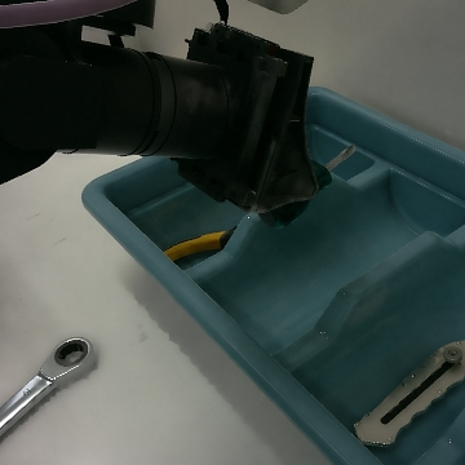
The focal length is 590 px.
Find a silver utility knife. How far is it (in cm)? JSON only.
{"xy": [399, 413], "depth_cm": 43.7}
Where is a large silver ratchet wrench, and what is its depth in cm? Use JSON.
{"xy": [26, 397], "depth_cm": 47.9}
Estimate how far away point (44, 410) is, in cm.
47.9
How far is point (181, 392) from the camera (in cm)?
48.1
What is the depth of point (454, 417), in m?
0.429
